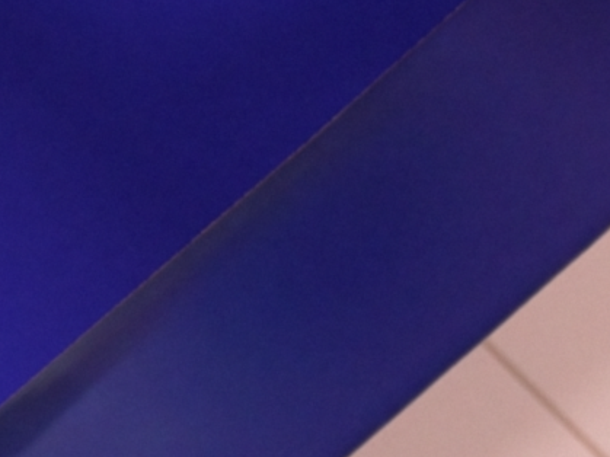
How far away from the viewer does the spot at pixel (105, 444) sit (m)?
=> 0.517 meters
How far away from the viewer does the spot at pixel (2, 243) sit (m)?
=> 0.736 meters
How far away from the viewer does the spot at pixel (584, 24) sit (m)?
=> 0.544 meters
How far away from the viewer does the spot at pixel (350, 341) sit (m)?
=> 0.526 meters
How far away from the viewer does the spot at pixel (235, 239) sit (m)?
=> 0.531 meters
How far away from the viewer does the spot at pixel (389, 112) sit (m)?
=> 0.540 meters
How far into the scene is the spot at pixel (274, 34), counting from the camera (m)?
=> 0.759 meters
